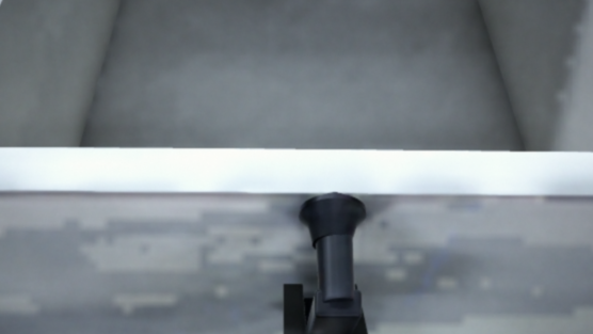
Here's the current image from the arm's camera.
point 463,136 depth from viewpoint = 34 cm.
measured distance point 209,265 to point 109,159 = 5 cm.
point 365,229 observed depth = 16 cm.
camera range to point 209,265 = 18 cm.
point 44,159–point 250,38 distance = 27 cm.
closer one (point 250,38, point 374,248) = Point 374,248.
